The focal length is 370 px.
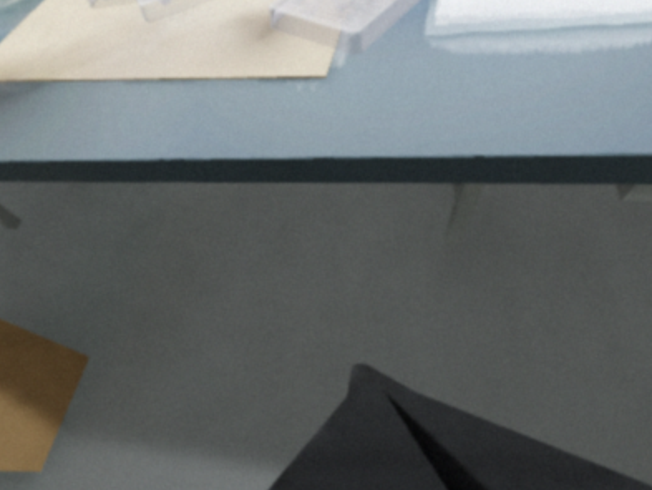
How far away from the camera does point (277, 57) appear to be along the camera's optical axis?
12.38 inches

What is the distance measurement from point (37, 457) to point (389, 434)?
1127 mm

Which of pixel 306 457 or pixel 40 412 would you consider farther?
pixel 40 412

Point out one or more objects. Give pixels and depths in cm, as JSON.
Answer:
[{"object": "clear plastic tray", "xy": [329, 0], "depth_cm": 32.0}]

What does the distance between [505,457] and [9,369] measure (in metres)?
1.014

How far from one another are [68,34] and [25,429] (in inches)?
33.72

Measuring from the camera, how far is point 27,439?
79.1cm

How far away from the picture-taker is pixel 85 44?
366 millimetres

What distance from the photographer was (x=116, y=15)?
1.280 feet

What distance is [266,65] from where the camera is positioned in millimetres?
310

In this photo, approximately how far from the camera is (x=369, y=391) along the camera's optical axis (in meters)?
0.080

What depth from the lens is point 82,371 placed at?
37.08 inches

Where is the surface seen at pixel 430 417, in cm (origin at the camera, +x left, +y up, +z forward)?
(-1.7, -2.9, 6.4)

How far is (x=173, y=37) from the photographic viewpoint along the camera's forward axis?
0.352 meters

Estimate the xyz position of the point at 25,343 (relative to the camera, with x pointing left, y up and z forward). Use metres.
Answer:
(0.673, -0.216, 0.777)

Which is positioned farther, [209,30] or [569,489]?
[209,30]
